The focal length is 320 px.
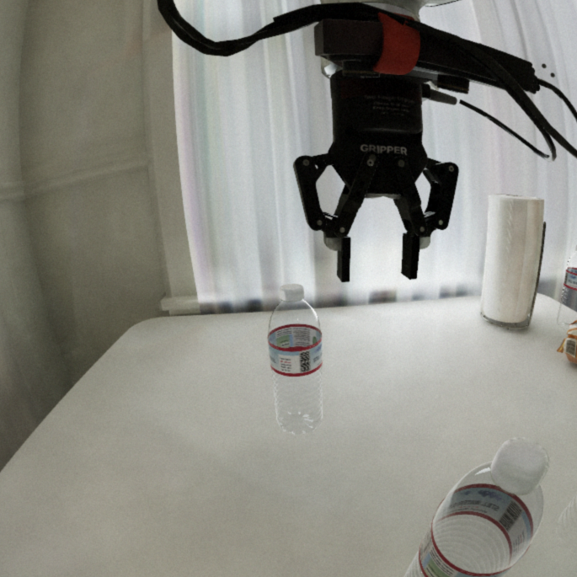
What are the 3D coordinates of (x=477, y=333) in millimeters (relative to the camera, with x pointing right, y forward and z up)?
(404, 602, -97)

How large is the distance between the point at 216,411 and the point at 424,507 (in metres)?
0.314

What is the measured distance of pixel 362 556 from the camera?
21.9 centimetres

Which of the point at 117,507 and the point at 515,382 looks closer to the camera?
the point at 117,507

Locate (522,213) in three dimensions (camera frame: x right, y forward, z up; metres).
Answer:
(0.477, 0.522, 0.151)

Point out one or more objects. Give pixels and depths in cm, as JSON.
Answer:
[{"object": "clear water bottle", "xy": [301, 393], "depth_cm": 36.5}]

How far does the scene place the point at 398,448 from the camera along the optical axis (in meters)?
0.350

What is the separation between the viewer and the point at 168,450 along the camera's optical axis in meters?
0.365

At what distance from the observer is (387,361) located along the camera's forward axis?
21.54 inches

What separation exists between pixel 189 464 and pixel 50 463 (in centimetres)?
20.9

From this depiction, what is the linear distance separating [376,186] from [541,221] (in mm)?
591

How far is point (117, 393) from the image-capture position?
484 millimetres

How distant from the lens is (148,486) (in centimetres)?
30.4

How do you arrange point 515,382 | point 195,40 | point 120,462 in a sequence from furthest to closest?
point 515,382, point 120,462, point 195,40

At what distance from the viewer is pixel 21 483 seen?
0.262 m

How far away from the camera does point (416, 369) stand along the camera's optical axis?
0.513 metres

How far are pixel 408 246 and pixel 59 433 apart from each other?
21.07 inches

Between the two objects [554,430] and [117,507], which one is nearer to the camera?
[117,507]
